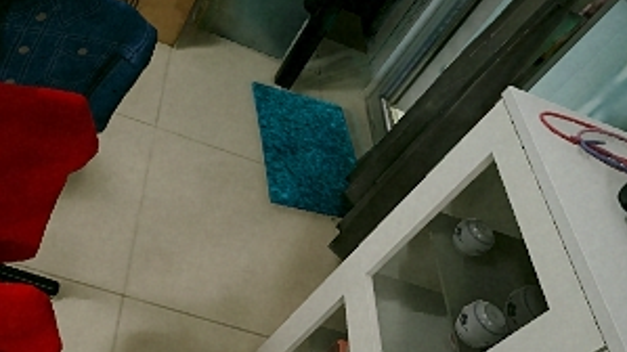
> In three-dimensional space, how far apart are the spot at <193, 47> and the spot at <284, 288>? A rough figure will do. Spell it out.
three feet
> Estimate how far from the lens the spot at <284, 288> is. A rough figure will do. Spell it out.
six feet
> Is the spot at <303, 57> or the spot at <510, 344> the nearer one?
the spot at <510, 344>
> how far is the spot at <510, 344> from the spot at <303, 57> in real life
A rough figure will do. Spell it out.
five feet
> What's the distance to the spot at <317, 162> from the camera position? A rough figure will do. Spell it out.
seven feet
> What's the z-distance of the spot at <193, 47> from the camera? A rough figure will do. Spell it out.
seven feet
> From this vantage point, how far off is the spot at <328, 17>? A rough figure will do. Spell it out.
seven feet
> What's the depth to the spot at <206, 66>? A rough figure will do. Spell it out.
seven feet
